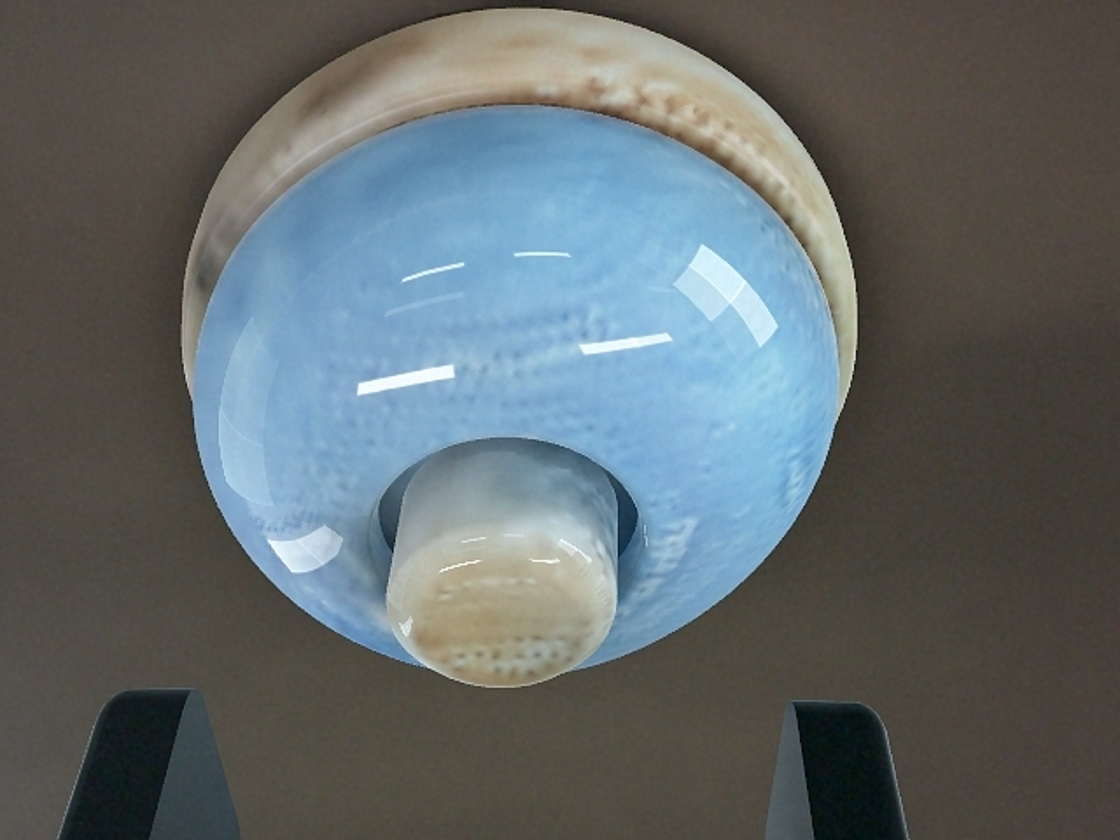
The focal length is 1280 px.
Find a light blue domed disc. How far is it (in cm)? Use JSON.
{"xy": [478, 385], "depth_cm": 9.7}
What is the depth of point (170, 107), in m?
0.120
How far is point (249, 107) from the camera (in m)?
0.120
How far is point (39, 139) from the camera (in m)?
0.122
